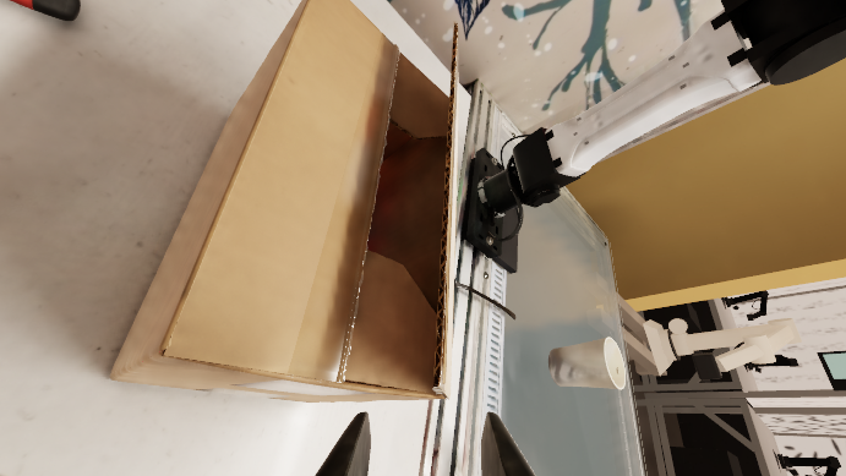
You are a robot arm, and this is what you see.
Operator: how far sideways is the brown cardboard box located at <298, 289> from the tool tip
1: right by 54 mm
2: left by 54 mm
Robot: 2
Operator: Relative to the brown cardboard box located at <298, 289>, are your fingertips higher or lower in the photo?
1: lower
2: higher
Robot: 1
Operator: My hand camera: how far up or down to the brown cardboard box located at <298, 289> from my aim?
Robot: Up by 13 mm.
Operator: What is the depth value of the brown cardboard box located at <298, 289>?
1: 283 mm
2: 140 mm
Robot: 2
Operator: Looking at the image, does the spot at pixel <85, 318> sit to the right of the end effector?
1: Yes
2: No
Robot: 2
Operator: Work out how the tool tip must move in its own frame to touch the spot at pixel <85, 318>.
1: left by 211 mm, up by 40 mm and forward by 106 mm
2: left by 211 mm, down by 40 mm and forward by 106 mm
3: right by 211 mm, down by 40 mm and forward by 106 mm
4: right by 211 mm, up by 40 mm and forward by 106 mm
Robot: 2
